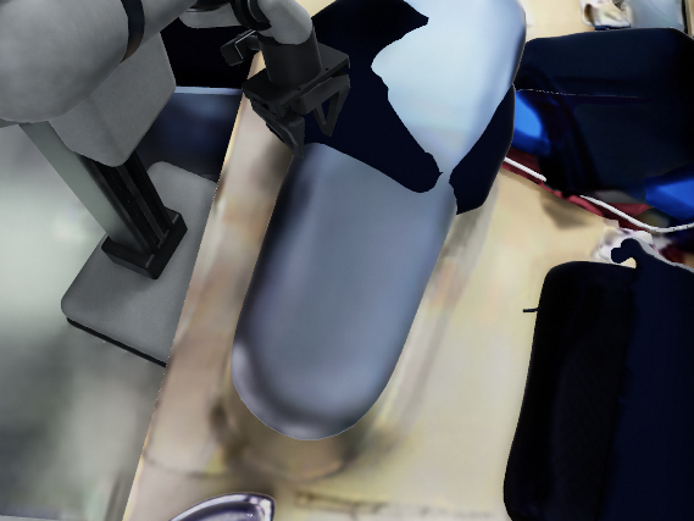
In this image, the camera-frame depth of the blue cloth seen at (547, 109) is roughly eighty-two centimetres.
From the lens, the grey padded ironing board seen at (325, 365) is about fifty-eight centimetres away.
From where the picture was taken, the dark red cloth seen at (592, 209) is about eighty-one centimetres away.
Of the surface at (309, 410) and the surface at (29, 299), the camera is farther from the surface at (29, 299).
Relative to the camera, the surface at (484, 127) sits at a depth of seventy-four centimetres.
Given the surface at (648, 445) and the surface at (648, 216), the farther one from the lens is the surface at (648, 216).
